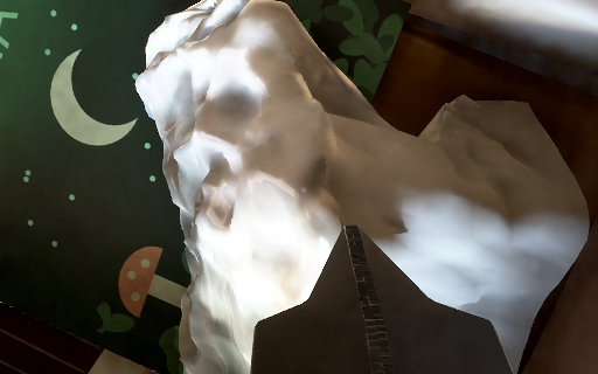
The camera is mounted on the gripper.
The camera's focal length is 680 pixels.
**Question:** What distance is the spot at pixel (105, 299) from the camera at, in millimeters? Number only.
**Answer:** 335

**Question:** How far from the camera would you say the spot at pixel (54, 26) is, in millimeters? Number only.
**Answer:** 318

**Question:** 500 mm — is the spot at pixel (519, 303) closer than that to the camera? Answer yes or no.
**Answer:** yes

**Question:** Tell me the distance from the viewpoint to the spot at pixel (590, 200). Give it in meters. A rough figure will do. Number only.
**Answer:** 0.32

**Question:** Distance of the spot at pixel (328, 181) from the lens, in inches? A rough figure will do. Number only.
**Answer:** 8

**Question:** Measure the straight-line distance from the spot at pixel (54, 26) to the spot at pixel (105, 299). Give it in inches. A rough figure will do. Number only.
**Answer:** 5

